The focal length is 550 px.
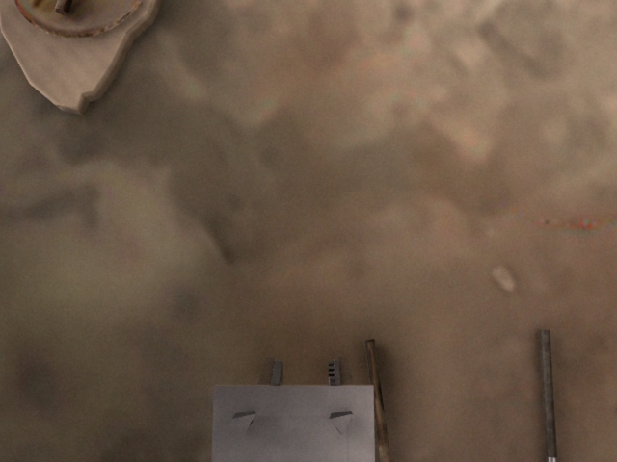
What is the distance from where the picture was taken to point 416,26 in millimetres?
271

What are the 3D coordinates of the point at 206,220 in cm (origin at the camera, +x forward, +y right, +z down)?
(25.8, -4.7, -0.5)

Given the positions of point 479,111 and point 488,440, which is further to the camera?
point 479,111

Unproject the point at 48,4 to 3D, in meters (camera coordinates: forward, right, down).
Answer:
(0.272, -0.127, -0.111)

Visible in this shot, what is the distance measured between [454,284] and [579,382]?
6.7cm

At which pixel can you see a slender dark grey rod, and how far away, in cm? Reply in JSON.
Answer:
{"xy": [545, 356], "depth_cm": 23.4}

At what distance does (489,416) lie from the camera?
23.5 centimetres

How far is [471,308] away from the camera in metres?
0.244

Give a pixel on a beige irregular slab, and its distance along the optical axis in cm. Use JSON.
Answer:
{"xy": [43, 64], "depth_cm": 26.8}

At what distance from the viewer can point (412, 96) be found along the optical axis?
264 mm

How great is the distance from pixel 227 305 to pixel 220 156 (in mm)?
71

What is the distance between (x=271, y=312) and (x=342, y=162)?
77 millimetres

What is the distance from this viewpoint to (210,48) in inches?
10.81

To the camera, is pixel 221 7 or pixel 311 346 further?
pixel 221 7

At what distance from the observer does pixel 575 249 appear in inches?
9.70

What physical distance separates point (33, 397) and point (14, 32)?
0.174m

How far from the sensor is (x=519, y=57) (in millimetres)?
265

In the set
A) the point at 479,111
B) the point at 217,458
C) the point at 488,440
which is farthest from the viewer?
the point at 479,111

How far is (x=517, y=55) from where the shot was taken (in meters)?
0.266
